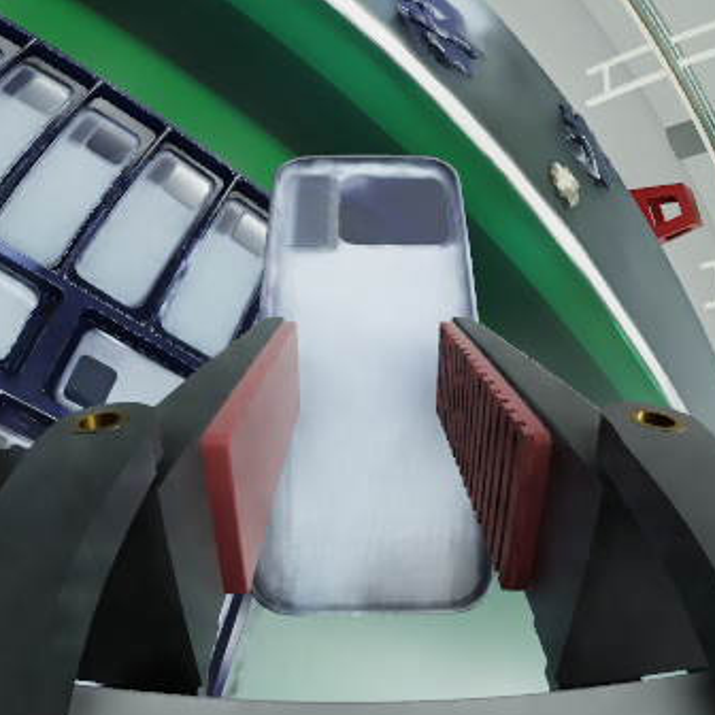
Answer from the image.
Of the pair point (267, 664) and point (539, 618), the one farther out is point (267, 664).
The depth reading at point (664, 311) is 1210 mm.
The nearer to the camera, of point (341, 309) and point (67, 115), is point (341, 309).
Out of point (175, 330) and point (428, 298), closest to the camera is point (428, 298).
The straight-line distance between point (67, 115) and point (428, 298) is 333 mm.
